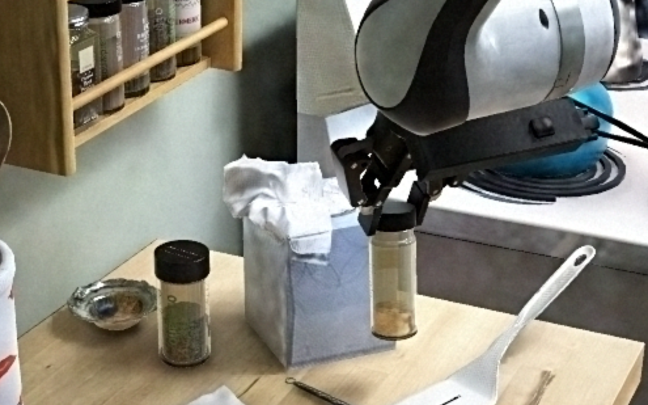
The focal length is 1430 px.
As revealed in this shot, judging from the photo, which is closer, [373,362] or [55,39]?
[55,39]

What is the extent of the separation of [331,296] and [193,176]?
0.396 m

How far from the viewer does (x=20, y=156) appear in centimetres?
121.7

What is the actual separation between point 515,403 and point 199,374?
0.924ft

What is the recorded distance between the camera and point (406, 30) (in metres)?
0.892

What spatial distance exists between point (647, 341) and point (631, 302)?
4.9 centimetres

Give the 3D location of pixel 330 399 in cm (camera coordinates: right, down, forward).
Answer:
(0.6, 16.9, 122.9)

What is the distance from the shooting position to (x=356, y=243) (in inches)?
49.95

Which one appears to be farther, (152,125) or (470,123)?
(152,125)

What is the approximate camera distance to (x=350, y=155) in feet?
3.681

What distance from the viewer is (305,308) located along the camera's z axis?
1.272 meters

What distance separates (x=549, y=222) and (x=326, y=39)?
1.052 ft

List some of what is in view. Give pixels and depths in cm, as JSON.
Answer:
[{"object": "white tissue", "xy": [254, 184], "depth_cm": 131.2}]

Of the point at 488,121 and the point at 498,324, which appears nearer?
the point at 488,121

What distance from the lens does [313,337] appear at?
1286 mm

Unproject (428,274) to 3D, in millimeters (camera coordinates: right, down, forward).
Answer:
(122, 84, 1668)

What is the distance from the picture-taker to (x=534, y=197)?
1.649 metres

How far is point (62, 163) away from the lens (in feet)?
3.940
